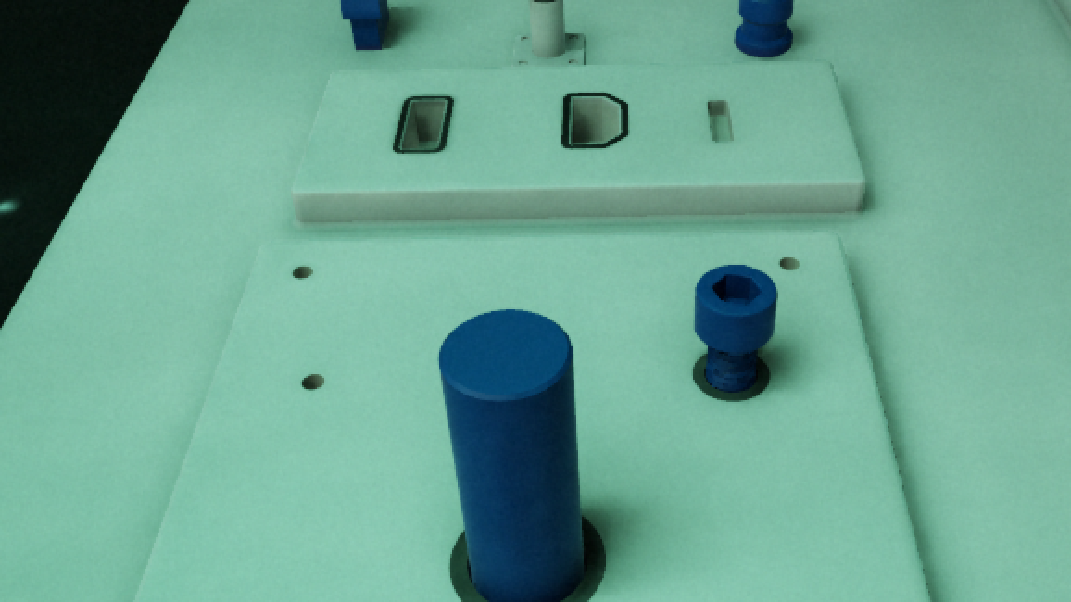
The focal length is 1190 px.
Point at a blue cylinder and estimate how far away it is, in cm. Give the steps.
Position in the image: (530, 489)
Edges: (454, 463), (577, 457)
Apparent size = sqrt((577 - 454)^2 + (463 - 457)^2) = 123 px
True size ≈ 1.6 cm
Depth = focal length * true size / apparent size = 1190 * 1.6 / 123 = 15.5 cm
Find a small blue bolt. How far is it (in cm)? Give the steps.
Position in the image: (734, 306)
Edges: (736, 265), (736, 392)
Apparent size = 392 - 265 = 127 px
True size ≈ 2.1 cm
Depth = focal length * true size / apparent size = 1190 * 2.1 / 127 = 19.7 cm
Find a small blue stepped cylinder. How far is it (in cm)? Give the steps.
Position in the image: (771, 13)
Edges: (739, 7), (792, 9)
Apparent size = sqrt((792 - 739)^2 + (9 - 7)^2) = 53 px
True size ≈ 1.3 cm
Depth = focal length * true size / apparent size = 1190 * 1.3 / 53 = 29.2 cm
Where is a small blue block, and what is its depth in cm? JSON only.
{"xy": [367, 15], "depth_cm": 29.4}
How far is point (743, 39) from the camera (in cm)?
29.3
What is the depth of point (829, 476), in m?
0.179
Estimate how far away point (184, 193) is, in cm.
25.6
